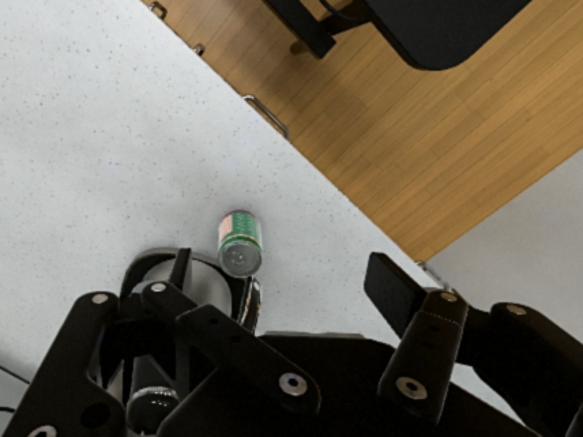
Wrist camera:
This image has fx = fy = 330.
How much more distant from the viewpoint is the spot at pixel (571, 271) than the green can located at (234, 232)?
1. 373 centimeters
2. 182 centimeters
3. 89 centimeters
3
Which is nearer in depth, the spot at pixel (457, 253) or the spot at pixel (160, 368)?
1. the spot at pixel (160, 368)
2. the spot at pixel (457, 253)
1
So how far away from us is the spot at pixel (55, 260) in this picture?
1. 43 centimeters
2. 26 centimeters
1
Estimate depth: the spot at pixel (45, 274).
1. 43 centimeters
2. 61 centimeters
1
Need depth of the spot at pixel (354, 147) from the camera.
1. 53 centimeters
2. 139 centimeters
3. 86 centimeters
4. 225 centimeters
2
